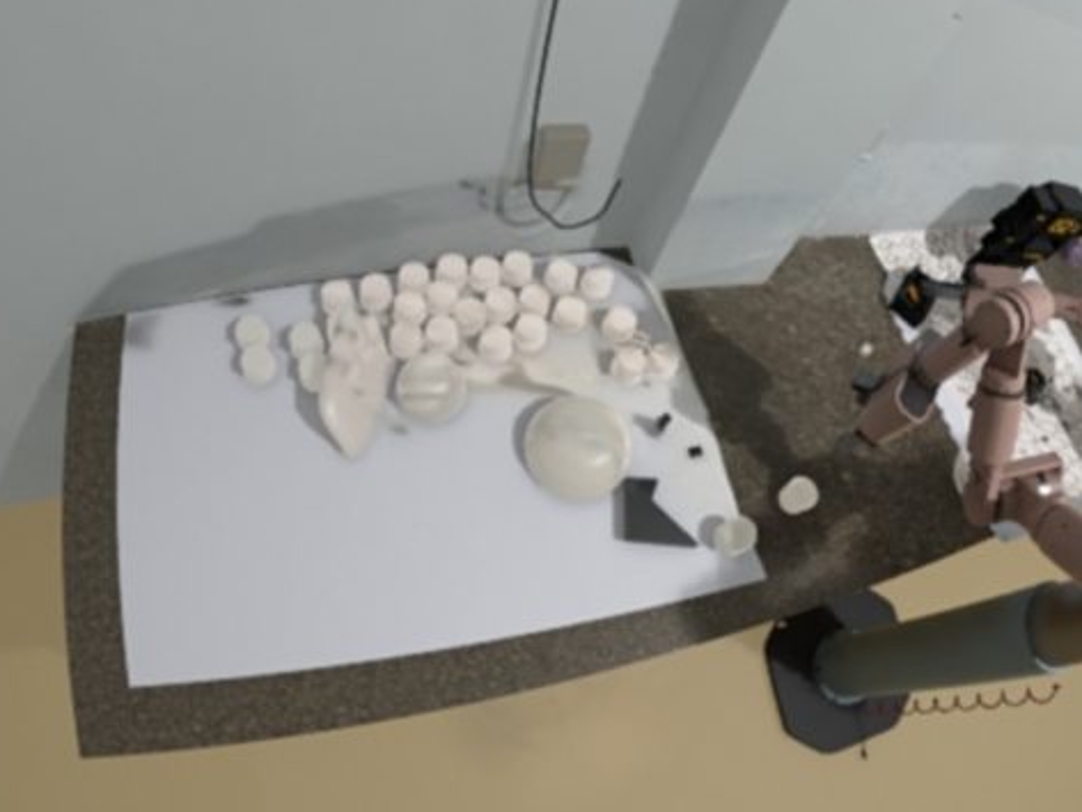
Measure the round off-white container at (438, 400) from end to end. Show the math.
Physical span ≈ 9.9 cm
Edges: (430, 351), (430, 421)
Span in pixels = 421 - 351 = 70 px
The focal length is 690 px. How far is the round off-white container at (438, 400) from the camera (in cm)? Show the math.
Depth = focal length · physical span / span in pixels = 690 · 9.9 / 70 = 97.6 cm
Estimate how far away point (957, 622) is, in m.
1.24
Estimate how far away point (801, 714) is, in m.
1.66
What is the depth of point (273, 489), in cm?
89.1
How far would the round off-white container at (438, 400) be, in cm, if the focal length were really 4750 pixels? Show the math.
Depth = focal length · physical span / span in pixels = 4750 · 9.9 / 70 = 671.8 cm
